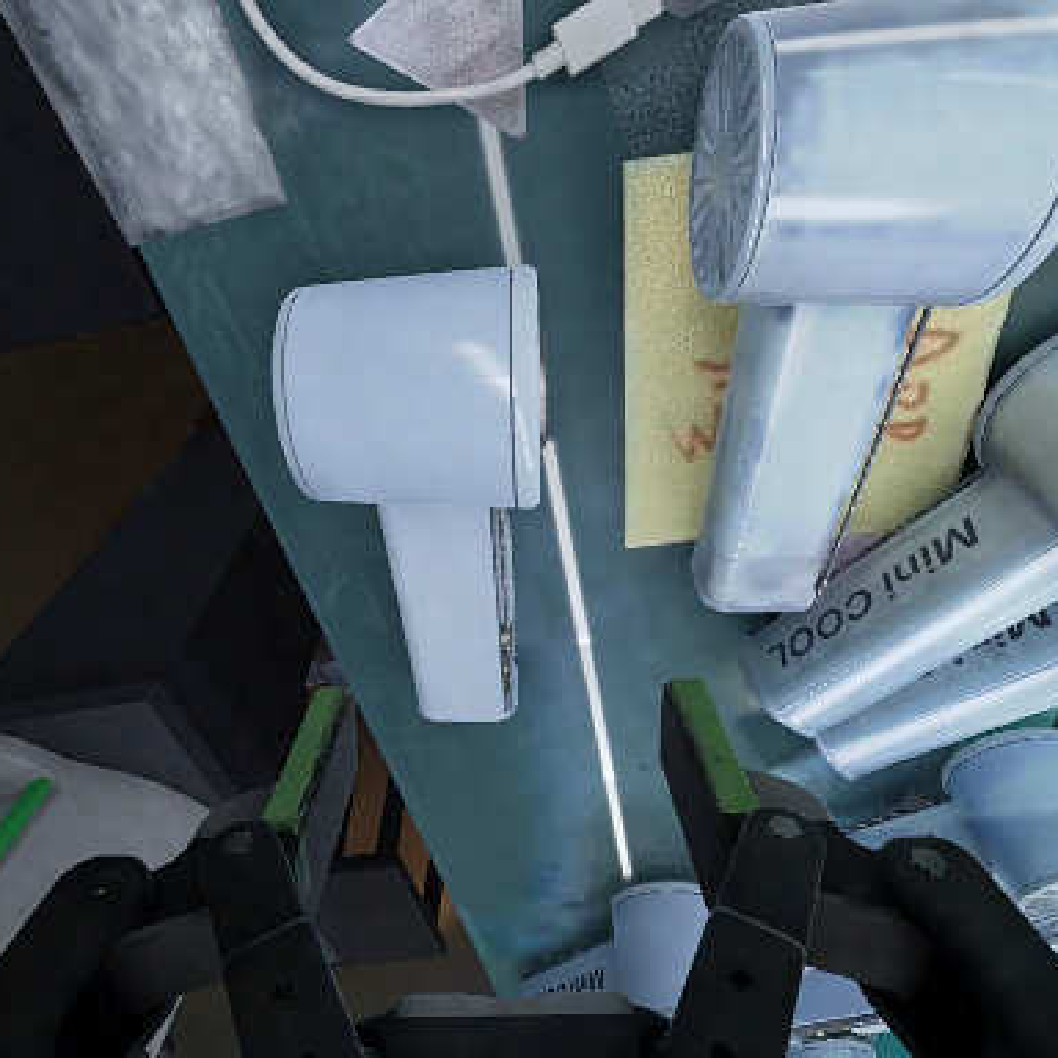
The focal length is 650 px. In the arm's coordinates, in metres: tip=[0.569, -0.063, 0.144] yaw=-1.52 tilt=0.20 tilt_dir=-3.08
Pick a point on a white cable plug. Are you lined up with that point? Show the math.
White cable plug: at (590, 39)
Going straight down, the gripper lands at: (504, 582)
Offset right in the image ~ 0.023 m
Offset up in the image ~ 0.129 m
Image right, in the arm's axes = (cos(yaw), sin(yaw)) = (cos(-1.52), sin(-1.52)) = (0.051, -0.999)
Image up, in the arm's axes = (-sin(yaw), cos(yaw)) = (0.999, 0.051)
Move = offset right * image right + offset up * image up = 0.023 * (0.051, -0.999) + 0.129 * (0.999, 0.051) = (0.130, -0.016) m
Goal = tip + move = (0.569, -0.063) + (0.130, -0.016) = (0.699, -0.079) m
Length of the move = sqrt(0.130**2 + (-0.016)**2) = 0.131 m
Lined up (within 0.02 m)? 0.131 >= 0.02, so no
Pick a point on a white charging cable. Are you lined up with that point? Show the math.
White charging cable: at (370, 95)
Going straight down, the gripper lands at: (504, 582)
Offset right in the image ~ -0.028 m
Offset up in the image ~ 0.121 m
Image right, in the arm's axes = (cos(yaw), sin(yaw)) = (cos(-1.52), sin(-1.52)) = (0.051, -0.999)
Image up, in the arm's axes = (-sin(yaw), cos(yaw)) = (0.999, 0.051)
Move = offset right * image right + offset up * image up = -0.028 * (0.051, -0.999) + 0.121 * (0.999, 0.051) = (0.119, 0.034) m
Goal = tip + move = (0.569, -0.063) + (0.119, 0.034) = (0.688, -0.029) m
Length of the move = sqrt(0.119**2 + 0.034**2) = 0.124 m
Lined up (within 0.02 m)? 0.124 >= 0.02, so no
